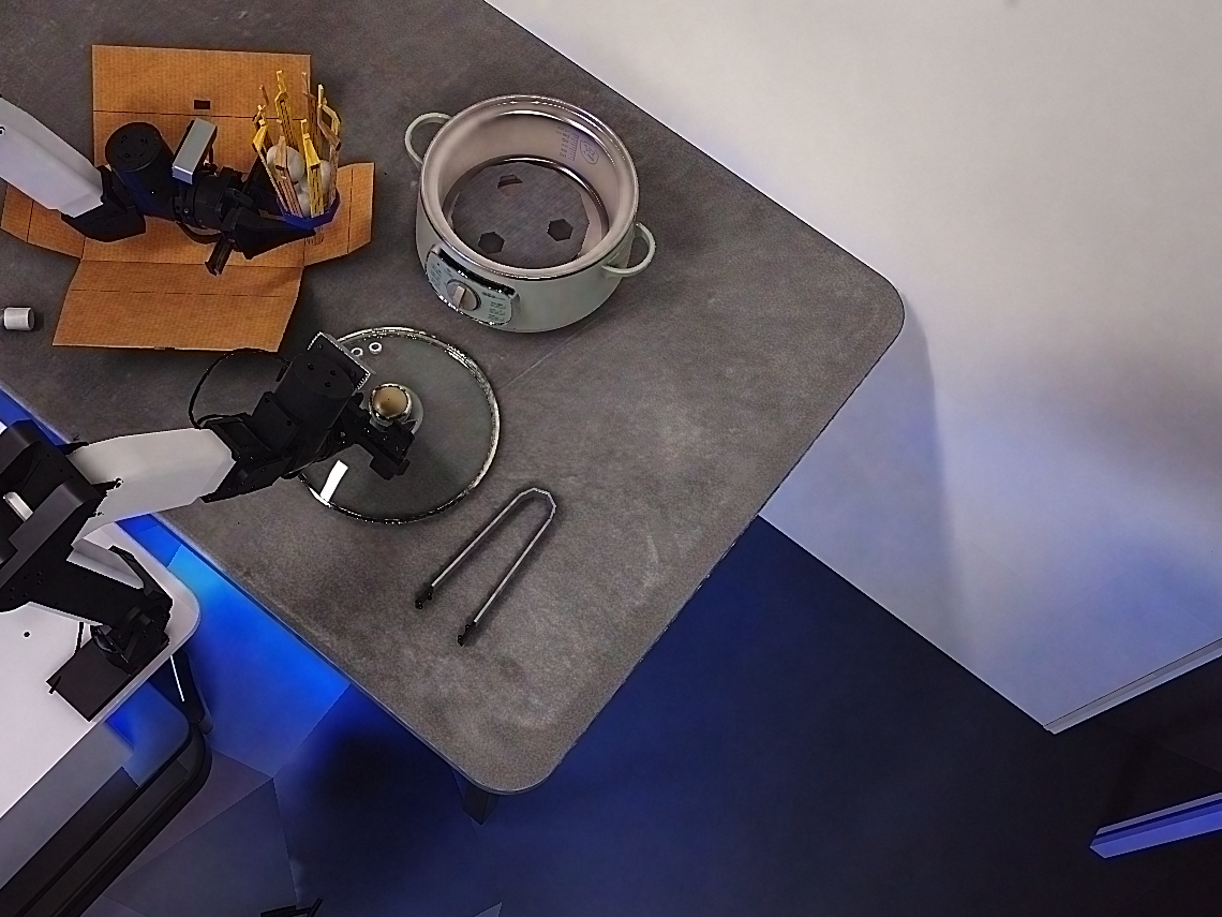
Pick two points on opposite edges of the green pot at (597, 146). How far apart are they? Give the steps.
Physical span ≈ 26.7 cm
Opposite edges: (499, 96), (556, 329)
Span in the image = √((556 - 499)² + (329 - 96)²) = 240 px
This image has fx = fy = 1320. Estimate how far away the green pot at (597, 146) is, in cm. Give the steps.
Depth = focal length · physical span / span in the image = 1320 · 26.7 / 240 = 146.8 cm
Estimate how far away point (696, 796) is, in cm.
209.6
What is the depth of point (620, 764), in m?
2.106
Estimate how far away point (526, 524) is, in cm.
143.7
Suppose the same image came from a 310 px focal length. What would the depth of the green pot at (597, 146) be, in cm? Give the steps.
Depth = focal length · physical span / span in the image = 310 · 26.7 / 240 = 34.5 cm
